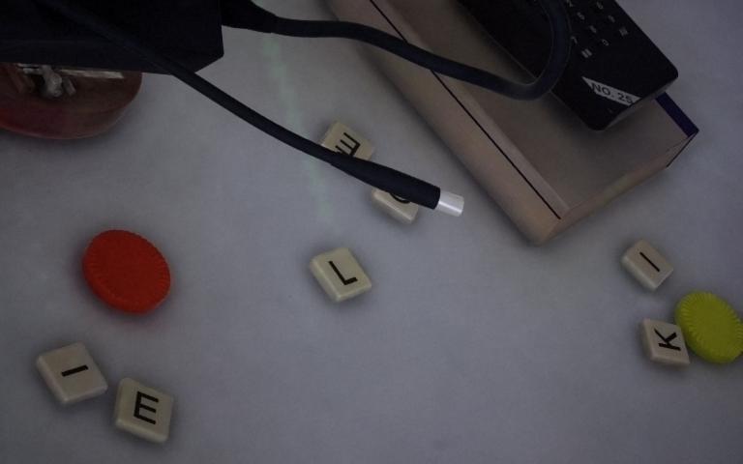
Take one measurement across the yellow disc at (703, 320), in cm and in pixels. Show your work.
Actual size ≈ 3.2 cm
Edge pixels: (682, 299), (738, 355)
Apparent size = √((738 − 682)² + (355 − 299)²) = 79 px
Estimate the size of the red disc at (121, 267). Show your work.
Actual size ≈ 3.2 cm
Edge pixels: (90, 242), (162, 300)
Apparent size = √((162 − 90)² + (300 − 242)²) = 92 px
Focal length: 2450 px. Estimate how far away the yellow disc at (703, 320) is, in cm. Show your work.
Distance from the camera = focal length × actual size ÷ apparent size = 2450 × 3.2 ÷ 79 = 99.2 cm
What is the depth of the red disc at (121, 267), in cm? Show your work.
Distance from the camera = focal length × actual size ÷ apparent size = 2450 × 3.2 ÷ 92 = 85.2 cm
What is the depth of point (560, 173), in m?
0.979
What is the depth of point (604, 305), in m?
0.991
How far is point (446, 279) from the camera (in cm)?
95.1
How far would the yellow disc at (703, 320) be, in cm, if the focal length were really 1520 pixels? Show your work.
Distance from the camera = focal length × actual size ÷ apparent size = 1520 × 3.2 ÷ 79 = 61.6 cm
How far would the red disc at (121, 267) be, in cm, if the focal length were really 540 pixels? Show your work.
Distance from the camera = focal length × actual size ÷ apparent size = 540 × 3.2 ÷ 92 = 18.8 cm
